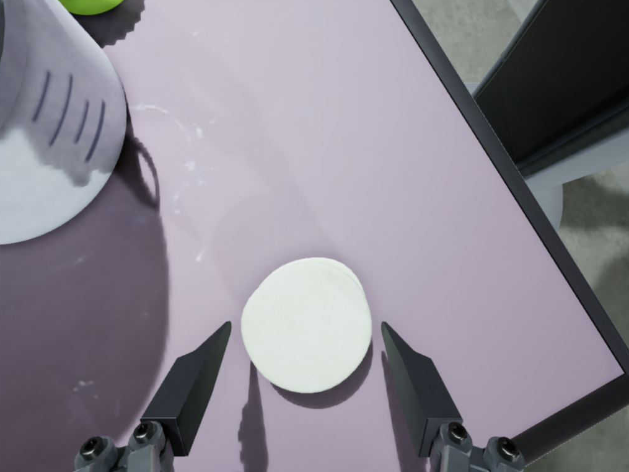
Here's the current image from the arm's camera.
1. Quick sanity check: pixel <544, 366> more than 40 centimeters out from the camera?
no
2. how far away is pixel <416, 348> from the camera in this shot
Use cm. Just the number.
17.7
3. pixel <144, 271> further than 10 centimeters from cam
yes
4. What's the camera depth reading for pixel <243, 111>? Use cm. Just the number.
19.2
